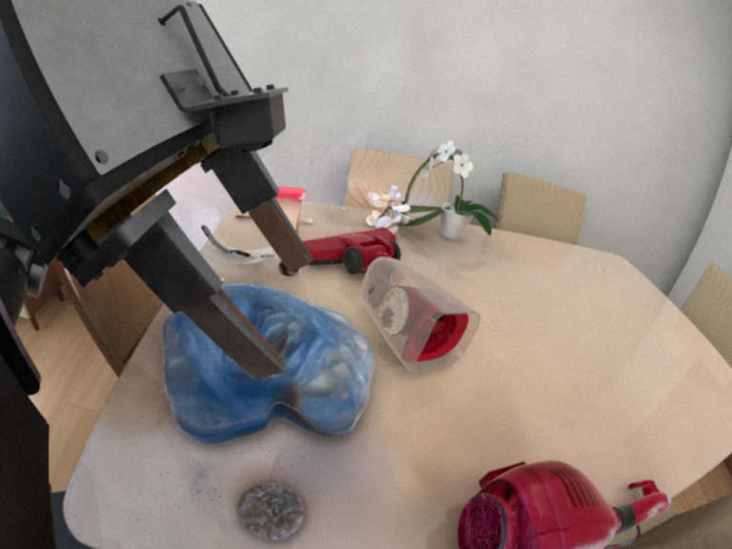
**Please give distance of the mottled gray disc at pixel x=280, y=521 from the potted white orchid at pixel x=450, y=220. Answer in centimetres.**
about 80.0 cm

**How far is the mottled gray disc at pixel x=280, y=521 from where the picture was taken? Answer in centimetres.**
about 25.6 cm

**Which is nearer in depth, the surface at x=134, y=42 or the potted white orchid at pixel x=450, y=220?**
the surface at x=134, y=42

